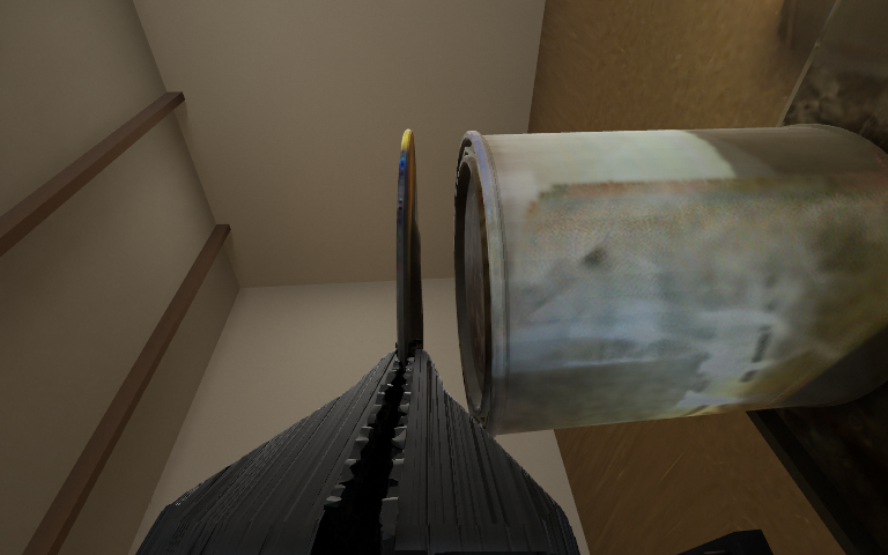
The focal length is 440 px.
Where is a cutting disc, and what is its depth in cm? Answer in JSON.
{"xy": [413, 245], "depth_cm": 13.7}
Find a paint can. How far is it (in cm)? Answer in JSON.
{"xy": [781, 215], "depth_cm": 12.2}
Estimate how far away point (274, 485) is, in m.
0.06
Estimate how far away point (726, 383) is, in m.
0.13
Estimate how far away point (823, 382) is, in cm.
13.6
